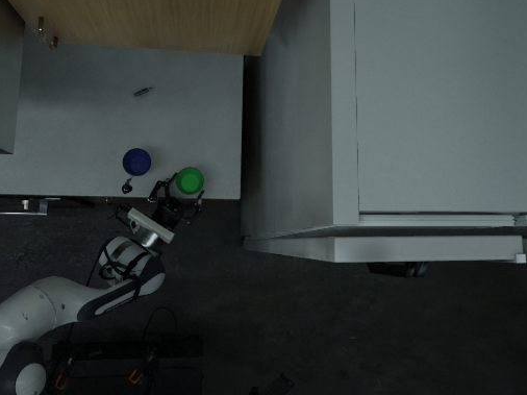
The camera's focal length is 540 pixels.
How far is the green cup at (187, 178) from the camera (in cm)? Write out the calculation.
True span: about 7.9 cm
Edge pixels: (180, 171), (199, 190)
Apparent span = sqrt((199 - 180)^2 + (190 - 171)^2) = 27 px
Distance = focal length * true span / apparent span = 540 * 7.9 / 27 = 158.0 cm
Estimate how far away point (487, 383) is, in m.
2.541
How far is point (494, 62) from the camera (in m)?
0.889
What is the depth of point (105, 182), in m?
1.570
